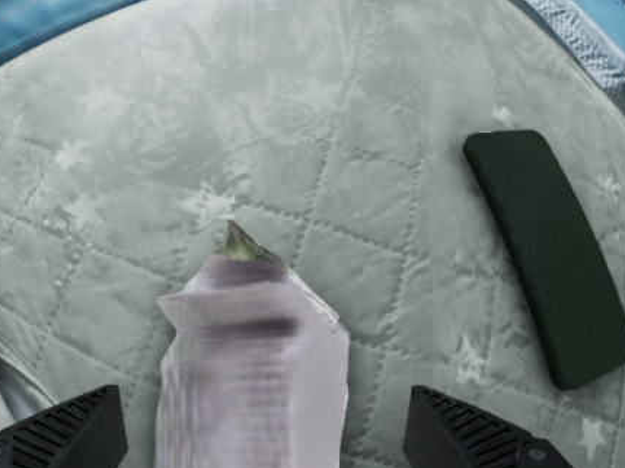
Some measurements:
**Which is closer to the camera if you compare the dark green phone seen at (507, 165) and the crumpled plastic packet seen at (252, 309)?**
crumpled plastic packet

**Which sits further from the lens, the spot at pixel (140, 424) or the spot at pixel (373, 158)?**
spot at pixel (373, 158)

**Need depth of the spot at pixel (446, 416) from the camera. Answer in centimeters.**
11.4

**Which has the larger distance to the camera, the spot at pixel (162, 340) or the spot at pixel (577, 239)?**
spot at pixel (577, 239)

**What's farther from the viewpoint: the spot at pixel (341, 8) or the spot at pixel (273, 223)?**
spot at pixel (341, 8)

